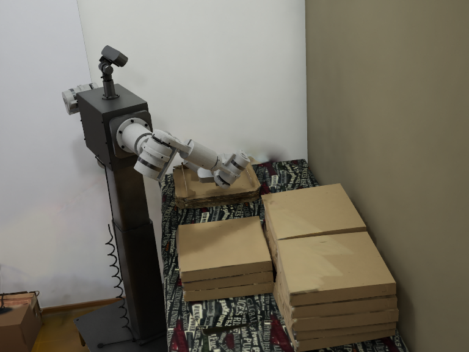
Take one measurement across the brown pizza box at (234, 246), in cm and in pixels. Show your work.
Real span: about 32.7 cm
Opposite edges: (177, 254), (266, 243)
Apparent span = sqrt((266 - 177)^2 + (254 - 243)^2) = 90 px
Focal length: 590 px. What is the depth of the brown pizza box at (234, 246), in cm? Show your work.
Depth = focal length * real span / apparent span = 590 * 32.7 / 90 = 214.4 cm
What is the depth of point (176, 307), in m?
2.099
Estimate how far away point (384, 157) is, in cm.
191.5
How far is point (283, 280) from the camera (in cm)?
187.4
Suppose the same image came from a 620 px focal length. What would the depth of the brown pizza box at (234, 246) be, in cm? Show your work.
Depth = focal length * real span / apparent span = 620 * 32.7 / 90 = 225.3 cm
